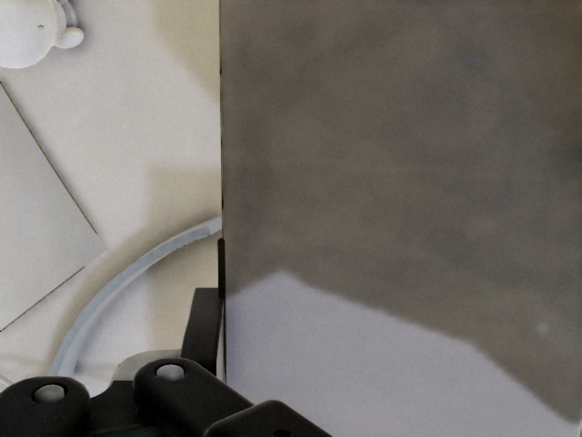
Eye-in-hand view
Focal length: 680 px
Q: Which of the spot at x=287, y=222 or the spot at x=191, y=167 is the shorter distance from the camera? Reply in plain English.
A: That would be the spot at x=287, y=222.
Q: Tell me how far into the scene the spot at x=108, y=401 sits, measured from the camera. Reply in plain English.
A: 11.5 cm.
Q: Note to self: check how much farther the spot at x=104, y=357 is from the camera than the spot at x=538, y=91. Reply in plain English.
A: Around 33.2 cm, I think.
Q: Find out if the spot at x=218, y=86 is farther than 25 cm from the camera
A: yes
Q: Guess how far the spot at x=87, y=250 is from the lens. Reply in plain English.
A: 43.1 cm from the camera.
